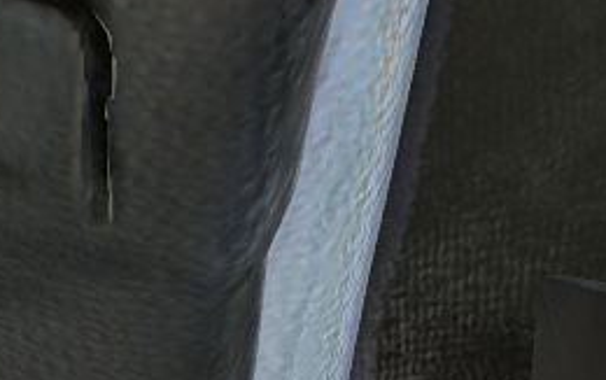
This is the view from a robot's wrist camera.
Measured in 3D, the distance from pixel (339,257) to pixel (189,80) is 73 mm.
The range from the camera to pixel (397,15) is 140 mm.
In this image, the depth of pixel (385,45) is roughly 141 mm.
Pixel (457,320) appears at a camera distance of 239 mm.
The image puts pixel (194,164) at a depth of 95 mm.
